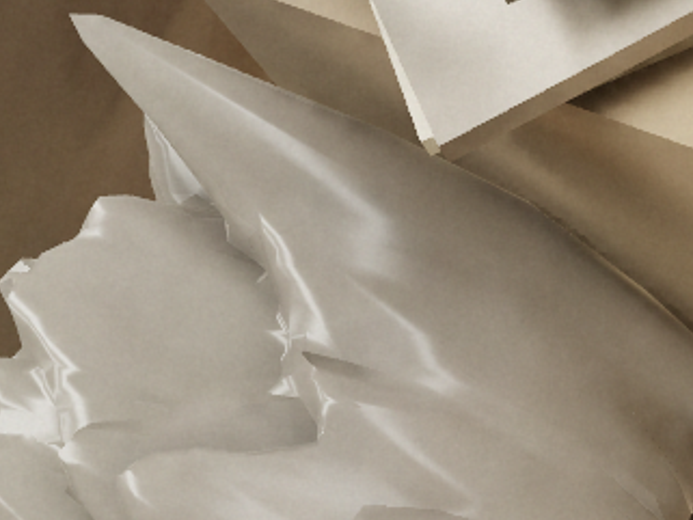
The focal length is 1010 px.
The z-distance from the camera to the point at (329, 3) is eleven centimetres.
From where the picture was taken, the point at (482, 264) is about twelve centimetres away.
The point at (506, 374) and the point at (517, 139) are three centimetres apart.
